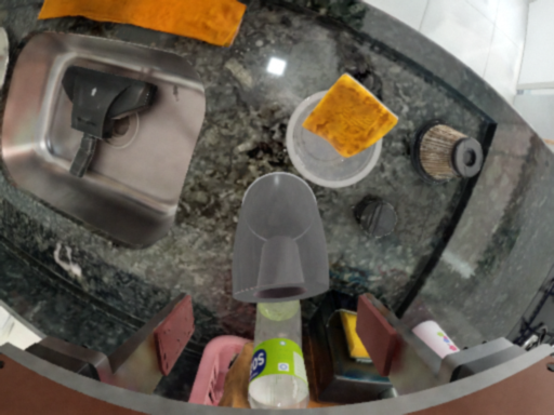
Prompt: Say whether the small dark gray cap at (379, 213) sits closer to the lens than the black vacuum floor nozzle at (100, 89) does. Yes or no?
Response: yes

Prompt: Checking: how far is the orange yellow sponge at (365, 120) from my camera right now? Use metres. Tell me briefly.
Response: From the lens, the orange yellow sponge at (365, 120) is about 0.258 m away.

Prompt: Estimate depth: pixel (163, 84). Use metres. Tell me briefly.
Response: The depth of pixel (163, 84) is 0.457 m.

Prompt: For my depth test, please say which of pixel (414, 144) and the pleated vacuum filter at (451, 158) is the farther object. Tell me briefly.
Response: As for pixel (414, 144) and the pleated vacuum filter at (451, 158), the farther away is pixel (414, 144).

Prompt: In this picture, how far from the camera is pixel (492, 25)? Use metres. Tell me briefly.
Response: Along the camera's viewing axis, pixel (492, 25) is 0.986 m out.

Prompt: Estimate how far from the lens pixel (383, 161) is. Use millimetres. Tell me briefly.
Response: Along the camera's viewing axis, pixel (383, 161) is 340 mm out.

